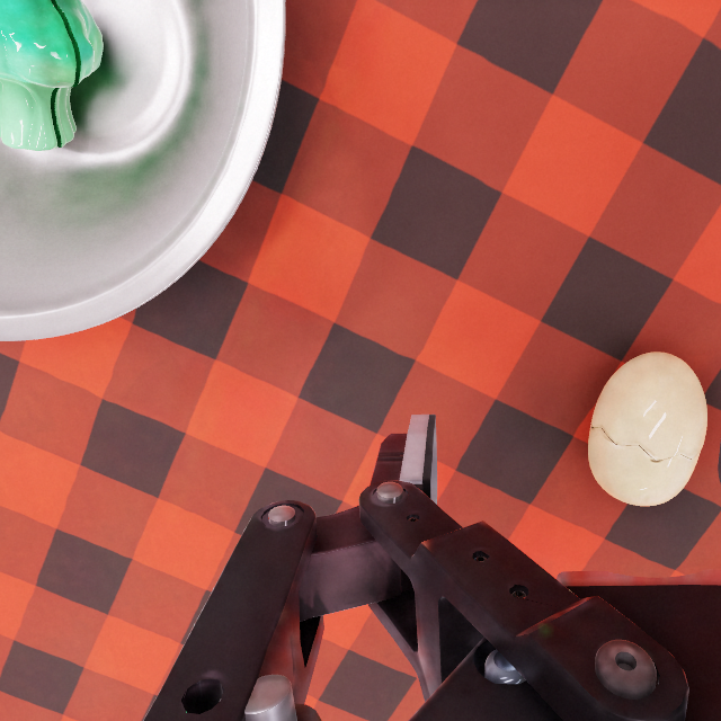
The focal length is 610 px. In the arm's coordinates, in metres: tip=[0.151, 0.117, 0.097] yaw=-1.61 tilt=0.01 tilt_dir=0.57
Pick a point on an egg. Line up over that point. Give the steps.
Egg: pixel (630, 402)
Where the gripper would land: (529, 335)
Gap right in the picture ≈ 0.035 m
Gap up in the picture ≈ -0.017 m
Picture right, in the arm's axes = (cos(yaw), sin(yaw)) = (cos(-1.61), sin(-1.61)) = (-0.039, -0.999)
Picture up, in the arm's axes = (-sin(yaw), cos(yaw)) = (0.999, -0.039)
Move = gap right × picture right + gap up × picture up = 0.035 × (-0.039, -0.999) + (-0.017) × (0.999, -0.039) = (-0.018, -0.034) m
New position = tip + move = (0.151, 0.117) + (-0.018, -0.034) = (0.133, 0.083) m
Length of the move = √((-0.018)² + (-0.034)²) = 0.038 m
Lined up before the move (within 0.02 m)? 0.038 ≥ 0.02, so no
